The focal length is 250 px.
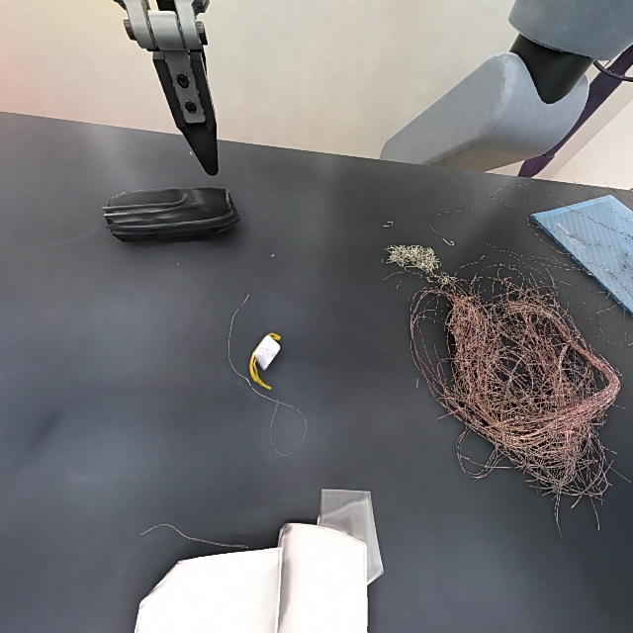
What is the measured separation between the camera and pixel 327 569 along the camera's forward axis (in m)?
0.148

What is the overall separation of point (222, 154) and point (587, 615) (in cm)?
53.2

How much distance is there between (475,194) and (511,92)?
192mm

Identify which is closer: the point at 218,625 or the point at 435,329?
the point at 218,625

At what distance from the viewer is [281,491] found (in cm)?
17.1

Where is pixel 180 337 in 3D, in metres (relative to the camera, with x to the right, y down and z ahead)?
(-0.112, 0.018, 0.208)

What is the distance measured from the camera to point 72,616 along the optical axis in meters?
0.132

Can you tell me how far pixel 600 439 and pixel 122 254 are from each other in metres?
0.470

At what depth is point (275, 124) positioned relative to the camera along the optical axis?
44.69 inches

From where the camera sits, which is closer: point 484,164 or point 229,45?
point 484,164

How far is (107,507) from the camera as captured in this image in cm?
15.3

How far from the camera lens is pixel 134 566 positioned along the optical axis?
144mm

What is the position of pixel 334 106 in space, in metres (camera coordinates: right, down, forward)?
(0.079, -0.907, 1.088)

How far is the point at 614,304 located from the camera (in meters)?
0.318

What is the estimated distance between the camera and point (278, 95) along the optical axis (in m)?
1.044

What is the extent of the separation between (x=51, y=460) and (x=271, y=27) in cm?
130.7

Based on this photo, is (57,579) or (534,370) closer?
(57,579)

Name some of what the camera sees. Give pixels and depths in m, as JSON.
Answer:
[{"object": "clear plastic sleeve", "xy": [341, 508], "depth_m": 0.170}, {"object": "white block", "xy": [271, 347], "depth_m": 0.212}, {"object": "black case", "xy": [146, 207], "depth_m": 0.236}, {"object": "blue plastic folder", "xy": [605, 280], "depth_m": 0.331}]
